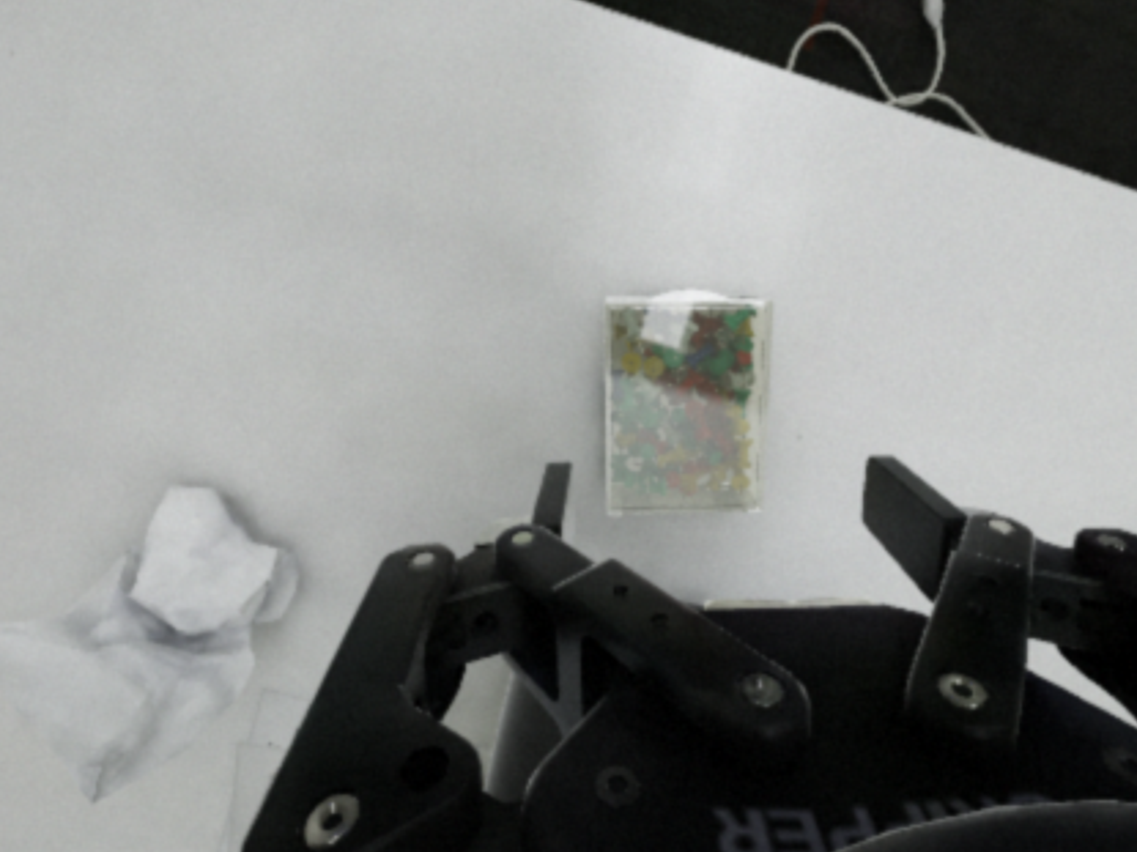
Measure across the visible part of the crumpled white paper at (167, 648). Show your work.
Actual span ~ 7.5 cm
Edges: (109, 569), (217, 717)
Apparent span = sqrt((217 - 109)**2 + (717 - 569)**2) = 183 px
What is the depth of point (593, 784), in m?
0.063
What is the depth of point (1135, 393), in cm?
25.4
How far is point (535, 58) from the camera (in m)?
0.215
